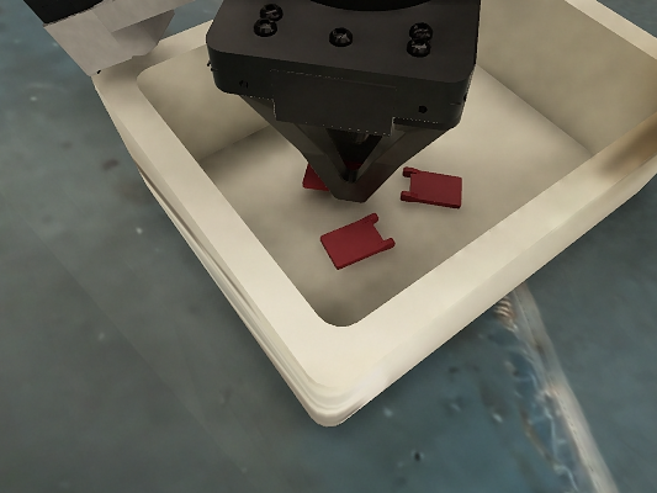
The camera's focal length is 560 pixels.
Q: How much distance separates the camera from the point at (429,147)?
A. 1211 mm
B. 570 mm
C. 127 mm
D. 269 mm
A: D. 269 mm
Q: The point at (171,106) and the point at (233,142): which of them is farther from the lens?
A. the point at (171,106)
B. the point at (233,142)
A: B. the point at (233,142)
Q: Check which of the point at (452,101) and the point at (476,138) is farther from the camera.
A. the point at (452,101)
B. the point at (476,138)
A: B. the point at (476,138)
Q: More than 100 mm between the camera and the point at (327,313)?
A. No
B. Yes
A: B. Yes
